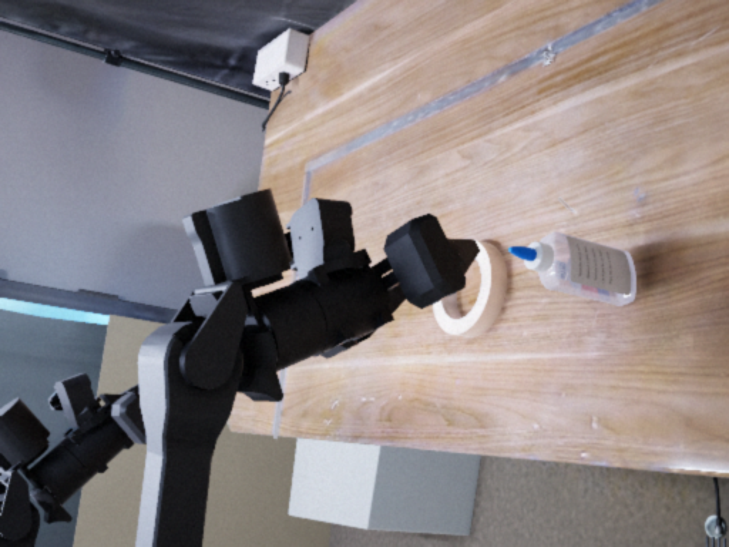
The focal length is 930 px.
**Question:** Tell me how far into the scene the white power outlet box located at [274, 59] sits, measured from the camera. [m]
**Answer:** Somewhere near 1.7 m.

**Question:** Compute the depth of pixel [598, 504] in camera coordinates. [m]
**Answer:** 2.1 m from the camera.

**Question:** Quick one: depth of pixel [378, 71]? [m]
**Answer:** It's about 1.5 m away.

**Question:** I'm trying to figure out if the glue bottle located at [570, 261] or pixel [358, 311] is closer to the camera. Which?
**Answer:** That would be pixel [358, 311].

